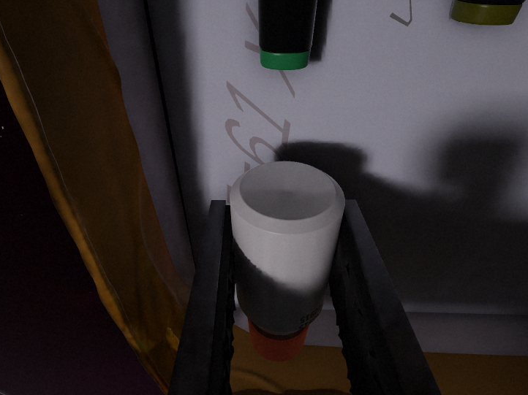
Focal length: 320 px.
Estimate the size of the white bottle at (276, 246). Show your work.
Actual size ~ 4.8 cm
Edge pixels: (259, 328), (295, 162)
Size in the image = sqrt((295 - 259)**2 + (328 - 162)**2) = 170 px
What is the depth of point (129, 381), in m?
0.215
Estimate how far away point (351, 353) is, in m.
0.072
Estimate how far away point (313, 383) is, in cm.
13.4
